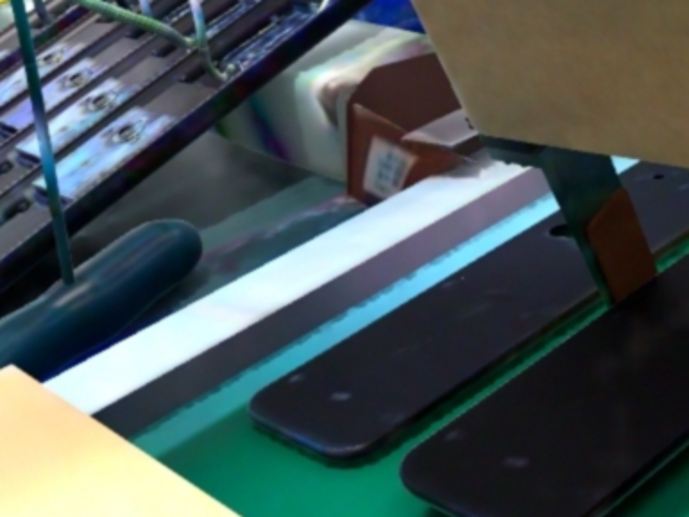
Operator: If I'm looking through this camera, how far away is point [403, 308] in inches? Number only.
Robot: 22.5
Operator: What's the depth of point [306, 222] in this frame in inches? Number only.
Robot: 29.2
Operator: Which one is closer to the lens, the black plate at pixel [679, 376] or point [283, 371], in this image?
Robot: black plate at pixel [679, 376]
